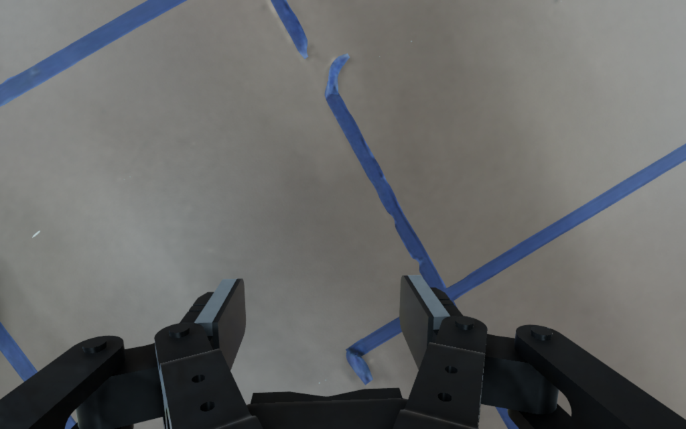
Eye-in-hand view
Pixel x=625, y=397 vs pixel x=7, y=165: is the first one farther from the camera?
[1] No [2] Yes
[1]
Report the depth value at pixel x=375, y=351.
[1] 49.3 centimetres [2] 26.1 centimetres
[2]
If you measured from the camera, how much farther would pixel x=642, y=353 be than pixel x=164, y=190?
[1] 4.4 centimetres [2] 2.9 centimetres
[1]
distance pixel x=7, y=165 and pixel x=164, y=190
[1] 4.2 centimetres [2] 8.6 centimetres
[2]
